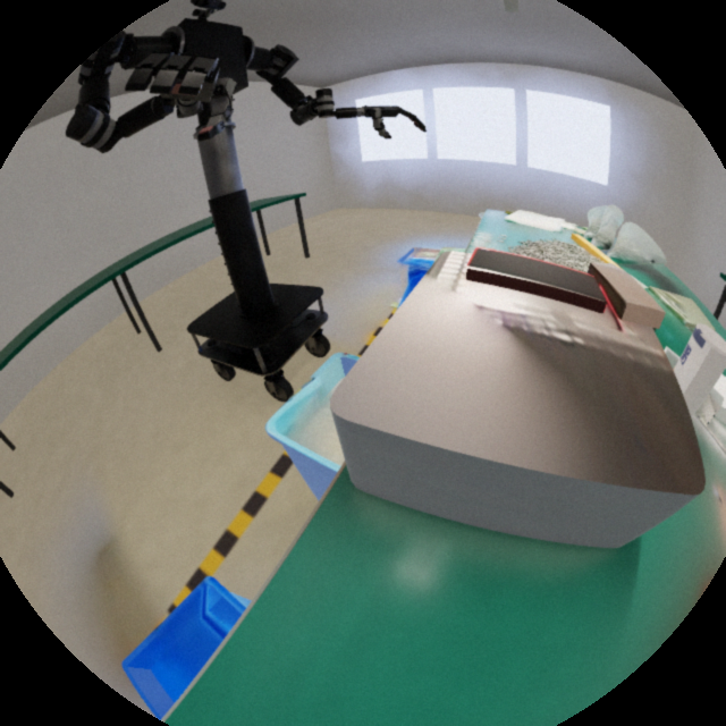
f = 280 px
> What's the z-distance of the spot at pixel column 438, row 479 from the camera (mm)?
I'd estimate 159 millimeters.
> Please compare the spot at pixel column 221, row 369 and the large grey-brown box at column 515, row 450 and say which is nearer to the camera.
The large grey-brown box at column 515, row 450 is closer to the camera.
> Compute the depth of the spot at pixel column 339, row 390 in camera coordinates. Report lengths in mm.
Looks like 177 millimeters.
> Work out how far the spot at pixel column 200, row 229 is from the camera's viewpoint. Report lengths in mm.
That's 1812 millimeters.
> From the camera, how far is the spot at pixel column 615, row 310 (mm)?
Close to 221 millimeters.
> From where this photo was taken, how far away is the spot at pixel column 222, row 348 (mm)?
Roughly 1306 millimeters from the viewpoint.
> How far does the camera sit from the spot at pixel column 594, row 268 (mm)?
I'd say 263 millimeters.
